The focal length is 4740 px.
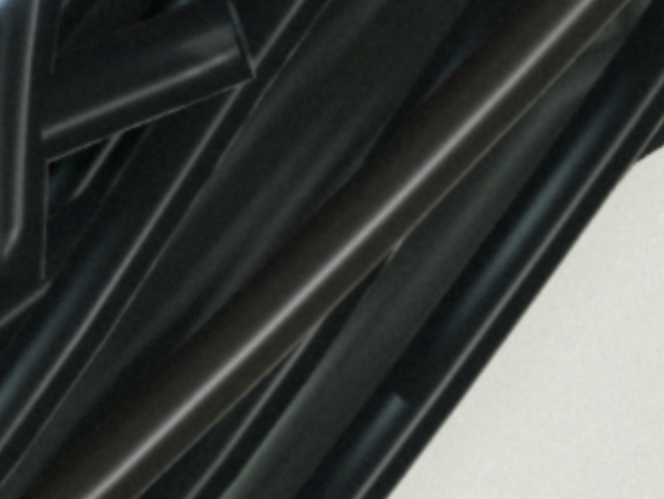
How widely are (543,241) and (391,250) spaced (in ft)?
0.057

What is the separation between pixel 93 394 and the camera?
0.535m

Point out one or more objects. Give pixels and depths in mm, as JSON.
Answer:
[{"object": "black cable", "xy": [157, 409], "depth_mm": 504}]

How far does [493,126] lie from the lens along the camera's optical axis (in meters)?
0.501

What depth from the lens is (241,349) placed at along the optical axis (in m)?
0.503

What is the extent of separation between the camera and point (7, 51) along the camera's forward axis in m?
0.503

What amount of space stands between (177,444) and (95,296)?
0.021 meters

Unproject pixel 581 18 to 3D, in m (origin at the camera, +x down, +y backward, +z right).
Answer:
(-0.024, -0.499, 0.026)

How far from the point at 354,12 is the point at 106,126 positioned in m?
0.040

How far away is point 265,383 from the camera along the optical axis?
52.4 cm

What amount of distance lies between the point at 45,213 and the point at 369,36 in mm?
47

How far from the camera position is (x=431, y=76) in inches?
20.57

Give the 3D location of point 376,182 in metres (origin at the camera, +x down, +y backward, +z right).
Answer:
(-0.007, -0.502, 0.005)

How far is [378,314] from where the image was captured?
1.728 feet

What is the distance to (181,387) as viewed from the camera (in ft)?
1.654
